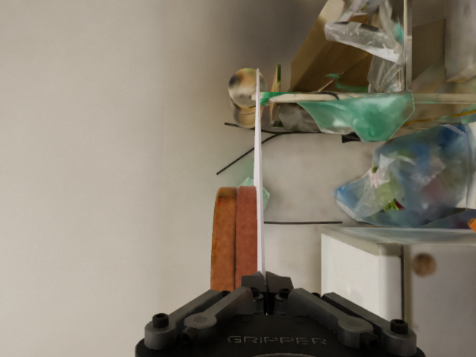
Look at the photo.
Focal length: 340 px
Input: how big is the blue plastic bag near (x=423, y=181) lengthwise
Reply in plain English.
Output: Roughly 44 cm.
Input: distance from the clear plastic strip near (x=348, y=36) to the blue plastic bag near (x=423, y=181)? Reply in plain English.
Output: roughly 46 cm
Input: Of the blue plastic bag near (x=423, y=181) and the thin white board near (x=262, y=260), which one is farther from the camera? Reply in plain English.
Output: That would be the blue plastic bag.
Input: i need the depth for the clear plastic strip near (x=348, y=36)
Reply in plain English.
Output: It's about 95 cm away.
Input: What distance is the green plastic bag near (x=343, y=116) from the camera at? Reply in plain English.
Output: I'd estimate 91 cm.
